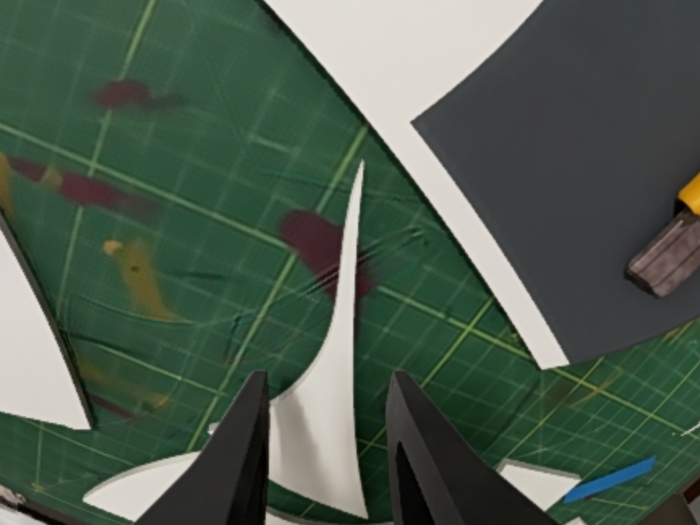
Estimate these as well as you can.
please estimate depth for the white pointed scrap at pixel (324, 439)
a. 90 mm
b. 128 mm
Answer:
b
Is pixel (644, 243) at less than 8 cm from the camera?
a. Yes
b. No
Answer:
b
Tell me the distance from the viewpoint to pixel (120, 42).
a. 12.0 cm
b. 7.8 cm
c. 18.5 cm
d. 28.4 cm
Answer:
b
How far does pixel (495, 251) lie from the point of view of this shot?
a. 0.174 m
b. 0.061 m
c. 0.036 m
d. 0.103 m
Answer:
d
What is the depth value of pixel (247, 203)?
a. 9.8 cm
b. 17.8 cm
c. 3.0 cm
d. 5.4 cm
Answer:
a
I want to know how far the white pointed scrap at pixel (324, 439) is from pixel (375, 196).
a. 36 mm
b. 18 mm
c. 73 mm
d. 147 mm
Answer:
c
